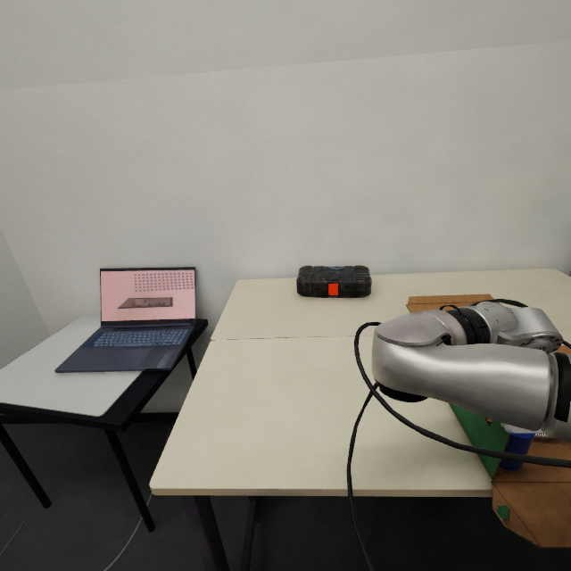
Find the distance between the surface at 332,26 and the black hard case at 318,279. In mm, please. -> Around 746 mm
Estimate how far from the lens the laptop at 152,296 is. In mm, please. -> Around 1247 mm
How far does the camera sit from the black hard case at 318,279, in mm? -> Around 1030 mm
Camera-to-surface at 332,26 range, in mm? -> Around 895 mm
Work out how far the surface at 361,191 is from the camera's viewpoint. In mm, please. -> Around 1086 mm
